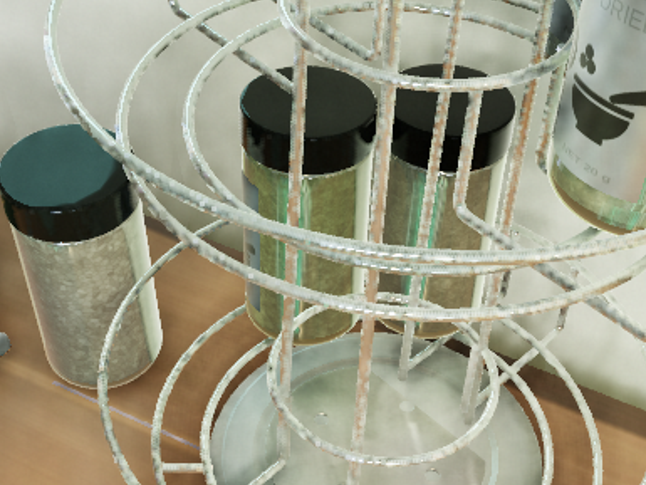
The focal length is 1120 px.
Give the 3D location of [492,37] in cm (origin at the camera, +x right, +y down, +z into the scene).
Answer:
(5.8, -7.0, 38.7)

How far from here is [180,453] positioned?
392mm

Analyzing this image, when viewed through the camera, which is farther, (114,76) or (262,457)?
(114,76)

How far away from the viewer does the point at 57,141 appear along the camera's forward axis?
0.371 meters

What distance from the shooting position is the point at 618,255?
1.358 feet

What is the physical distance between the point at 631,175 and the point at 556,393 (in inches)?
7.36

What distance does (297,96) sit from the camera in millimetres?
275

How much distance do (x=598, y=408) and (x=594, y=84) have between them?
0.200 meters

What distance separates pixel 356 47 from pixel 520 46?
8.4 centimetres

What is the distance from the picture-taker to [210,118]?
0.474m

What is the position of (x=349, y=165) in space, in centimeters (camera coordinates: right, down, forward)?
(0.8, -2.4, 35.2)

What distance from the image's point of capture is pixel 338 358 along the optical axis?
0.413 metres

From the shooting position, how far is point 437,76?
37.2 centimetres

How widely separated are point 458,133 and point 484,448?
11.2 centimetres

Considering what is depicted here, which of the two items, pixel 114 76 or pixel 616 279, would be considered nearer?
pixel 616 279

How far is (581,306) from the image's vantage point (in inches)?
17.19

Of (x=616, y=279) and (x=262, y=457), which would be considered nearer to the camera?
(x=616, y=279)
